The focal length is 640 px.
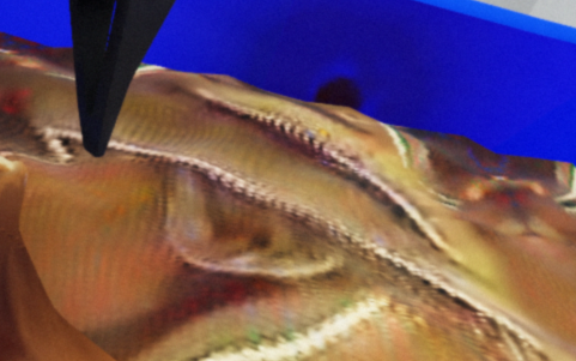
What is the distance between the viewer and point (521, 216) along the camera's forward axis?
492mm

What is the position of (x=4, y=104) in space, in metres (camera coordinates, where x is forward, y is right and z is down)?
(0.375, -0.174, -0.047)

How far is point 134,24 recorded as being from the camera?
0.206 m

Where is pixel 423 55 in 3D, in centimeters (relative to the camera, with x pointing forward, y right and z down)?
(57.5, 10.8, -10.3)

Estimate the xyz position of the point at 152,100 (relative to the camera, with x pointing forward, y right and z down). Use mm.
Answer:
(437, -94, -55)

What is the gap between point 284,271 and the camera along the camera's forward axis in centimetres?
31.0

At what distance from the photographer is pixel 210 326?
0.843 ft

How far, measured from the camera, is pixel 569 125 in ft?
2.106

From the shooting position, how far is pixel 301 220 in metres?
0.358

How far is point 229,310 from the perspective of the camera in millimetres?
269

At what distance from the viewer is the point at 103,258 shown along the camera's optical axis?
11.04 inches

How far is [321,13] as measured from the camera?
0.539 metres
